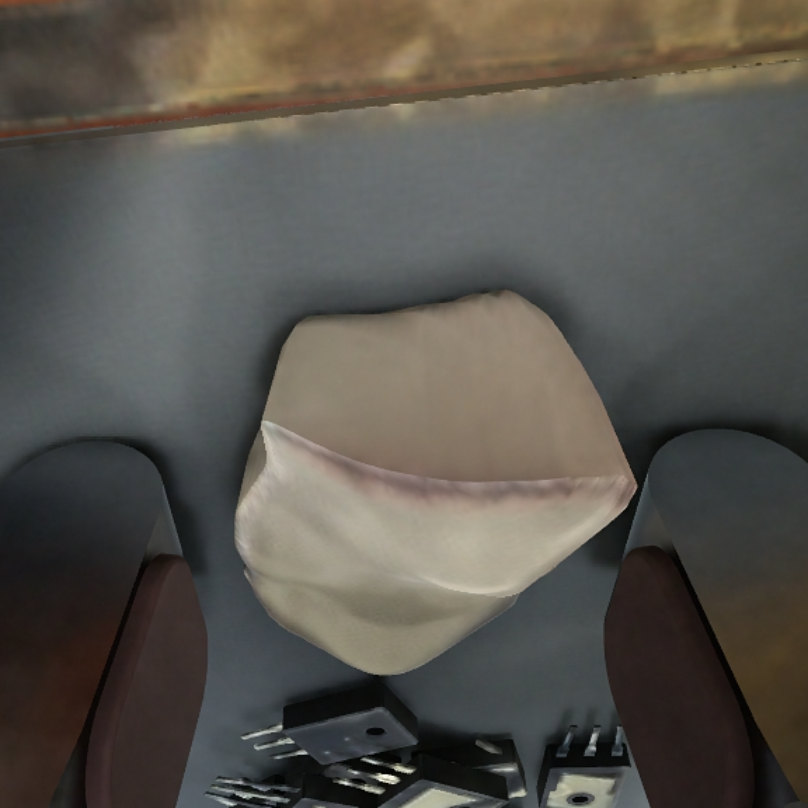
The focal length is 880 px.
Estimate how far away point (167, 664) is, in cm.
10.3
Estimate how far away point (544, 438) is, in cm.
7.6
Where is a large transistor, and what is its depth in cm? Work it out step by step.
Pixel: (438, 777)
Endpoints: (332, 780), (506, 780)
Size in pixels = 506 - 332 = 174 px
True size ≈ 3.4 cm
Distance from the camera = focal length · true size / size in pixels = 880 · 3.4 / 174 = 17.2 cm
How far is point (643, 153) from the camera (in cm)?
8.7
